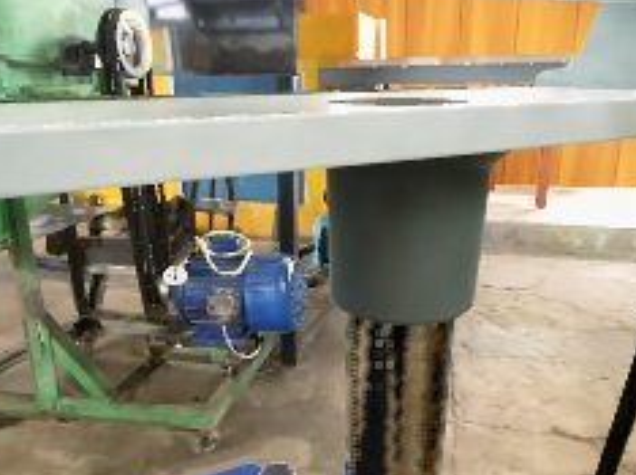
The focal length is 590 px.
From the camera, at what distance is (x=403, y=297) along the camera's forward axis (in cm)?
16.6

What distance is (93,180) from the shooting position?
9.7 cm

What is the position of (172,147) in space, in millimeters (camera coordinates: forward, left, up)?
(102, 25, 15)

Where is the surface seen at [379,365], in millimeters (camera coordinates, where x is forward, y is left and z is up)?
(182, -19, -41)

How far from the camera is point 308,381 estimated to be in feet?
5.109

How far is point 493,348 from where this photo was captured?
1.753 metres

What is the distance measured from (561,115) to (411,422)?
0.333 ft

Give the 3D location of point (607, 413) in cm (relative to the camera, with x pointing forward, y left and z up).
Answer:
(139.7, -69.0, -42.6)

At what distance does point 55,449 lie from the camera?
1.262 meters

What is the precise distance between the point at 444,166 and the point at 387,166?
0.014 meters

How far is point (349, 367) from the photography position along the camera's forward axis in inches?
7.67

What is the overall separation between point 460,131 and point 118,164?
0.243ft

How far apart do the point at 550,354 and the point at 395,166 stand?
5.687ft

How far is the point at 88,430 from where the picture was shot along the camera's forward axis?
4.374 feet

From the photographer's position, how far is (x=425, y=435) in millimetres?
190

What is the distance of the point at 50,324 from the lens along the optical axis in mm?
1206
